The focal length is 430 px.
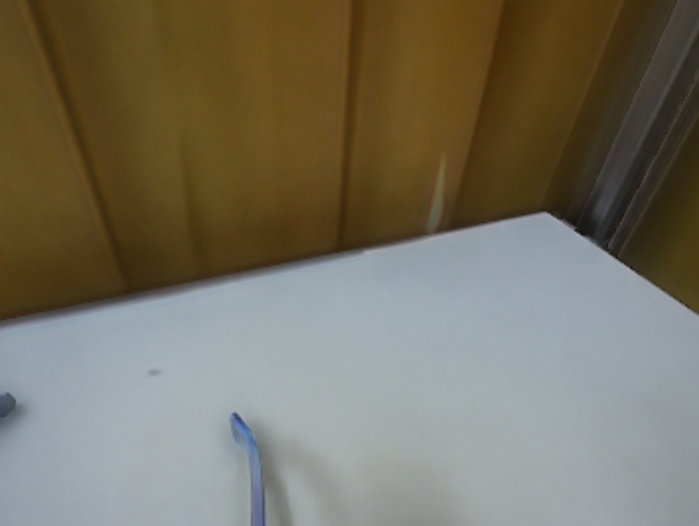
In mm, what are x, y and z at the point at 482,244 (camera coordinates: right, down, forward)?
(76, -9, 254)

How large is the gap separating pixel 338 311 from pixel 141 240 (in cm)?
10.0

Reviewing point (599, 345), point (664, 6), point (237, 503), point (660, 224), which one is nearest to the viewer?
point (237, 503)

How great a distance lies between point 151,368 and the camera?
169 millimetres

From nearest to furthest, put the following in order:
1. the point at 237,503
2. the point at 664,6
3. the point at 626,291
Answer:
the point at 237,503
the point at 626,291
the point at 664,6

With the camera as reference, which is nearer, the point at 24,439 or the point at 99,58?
the point at 24,439

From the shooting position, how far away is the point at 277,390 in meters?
0.163

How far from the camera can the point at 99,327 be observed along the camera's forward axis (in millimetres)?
186

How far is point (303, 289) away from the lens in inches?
8.42

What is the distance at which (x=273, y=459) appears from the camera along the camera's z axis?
14.0 centimetres

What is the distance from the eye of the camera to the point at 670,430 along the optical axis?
0.518 feet

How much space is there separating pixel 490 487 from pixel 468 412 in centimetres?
2.9

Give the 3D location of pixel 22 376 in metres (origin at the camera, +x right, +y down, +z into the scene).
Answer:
(-0.131, 0.046, 0.162)

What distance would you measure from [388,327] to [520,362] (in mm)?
57

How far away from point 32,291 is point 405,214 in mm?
198

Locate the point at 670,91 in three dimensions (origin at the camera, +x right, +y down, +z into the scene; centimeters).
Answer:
(17.6, -9.2, 25.8)

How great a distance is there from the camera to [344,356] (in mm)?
179

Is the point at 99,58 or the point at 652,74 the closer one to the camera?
the point at 99,58

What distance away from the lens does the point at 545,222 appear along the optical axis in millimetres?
276

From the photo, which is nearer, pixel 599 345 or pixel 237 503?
pixel 237 503

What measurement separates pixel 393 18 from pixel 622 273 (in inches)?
6.76

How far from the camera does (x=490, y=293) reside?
0.218 meters

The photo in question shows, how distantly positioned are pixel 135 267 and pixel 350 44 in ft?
0.471
